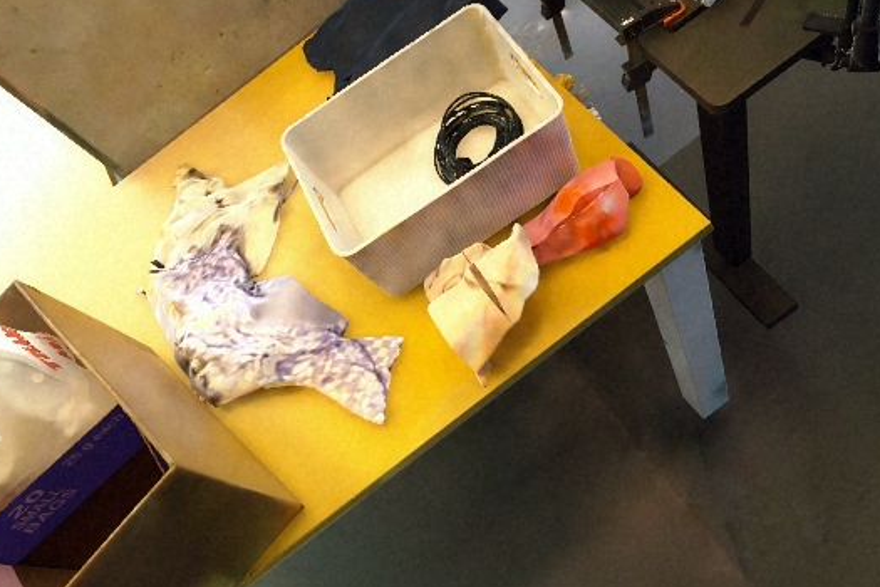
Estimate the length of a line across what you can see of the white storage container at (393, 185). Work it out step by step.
Real size ≈ 39.2 cm
Edge pixels: (320, 227), (543, 77)
Apparent size = √((543 − 320)² + (227 − 77)²) = 269 px
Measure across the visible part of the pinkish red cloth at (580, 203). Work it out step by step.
Real size ≈ 10.3 cm
Edge pixels: (570, 181), (601, 244)
Apparent size = √((601 − 570)² + (244 − 181)²) = 70 px
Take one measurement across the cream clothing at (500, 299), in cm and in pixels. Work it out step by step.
Real size ≈ 15.2 cm
Edge pixels: (442, 337), (537, 277)
Apparent size = √((537 − 442)² + (337 − 277)²) = 112 px
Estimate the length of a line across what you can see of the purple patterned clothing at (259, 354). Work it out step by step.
Real size ≈ 21.6 cm
Edge pixels: (234, 400), (299, 283)
Apparent size = √((299 − 234)² + (400 − 283)²) = 134 px
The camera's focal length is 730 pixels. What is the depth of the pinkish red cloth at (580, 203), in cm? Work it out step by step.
Depth = focal length × real size ÷ apparent size = 730 × 10.3 ÷ 70 = 107.4 cm
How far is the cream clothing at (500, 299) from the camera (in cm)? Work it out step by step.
Depth = focal length × real size ÷ apparent size = 730 × 15.2 ÷ 112 = 99.1 cm
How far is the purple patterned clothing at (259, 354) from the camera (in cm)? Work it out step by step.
Depth = focal length × real size ÷ apparent size = 730 × 21.6 ÷ 134 = 117.7 cm
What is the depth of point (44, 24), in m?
1.22
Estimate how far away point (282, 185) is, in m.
1.32
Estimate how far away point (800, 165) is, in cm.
191.4
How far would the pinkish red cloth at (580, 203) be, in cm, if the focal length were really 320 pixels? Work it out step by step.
Depth = focal length × real size ÷ apparent size = 320 × 10.3 ÷ 70 = 47.1 cm
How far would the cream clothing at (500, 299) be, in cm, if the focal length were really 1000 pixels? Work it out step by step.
Depth = focal length × real size ÷ apparent size = 1000 × 15.2 ÷ 112 = 135.7 cm
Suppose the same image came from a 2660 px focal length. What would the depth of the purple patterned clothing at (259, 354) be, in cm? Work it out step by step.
Depth = focal length × real size ÷ apparent size = 2660 × 21.6 ÷ 134 = 428.8 cm
